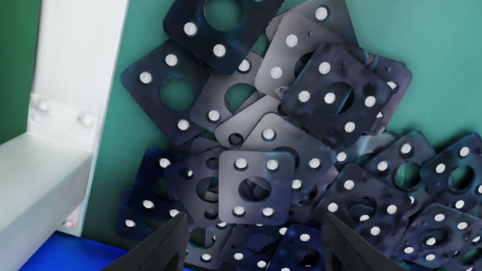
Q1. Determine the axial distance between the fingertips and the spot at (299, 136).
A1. 5.3 centimeters.

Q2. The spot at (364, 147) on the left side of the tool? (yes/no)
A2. No.

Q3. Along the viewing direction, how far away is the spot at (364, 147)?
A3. 17.4 centimeters.

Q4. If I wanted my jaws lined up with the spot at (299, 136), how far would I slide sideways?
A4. 2.6 centimeters right.

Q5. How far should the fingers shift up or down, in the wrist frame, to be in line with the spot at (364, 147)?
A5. 0.2 centimeters up.

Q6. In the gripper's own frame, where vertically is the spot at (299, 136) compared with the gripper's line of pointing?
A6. 1.6 centimeters up.

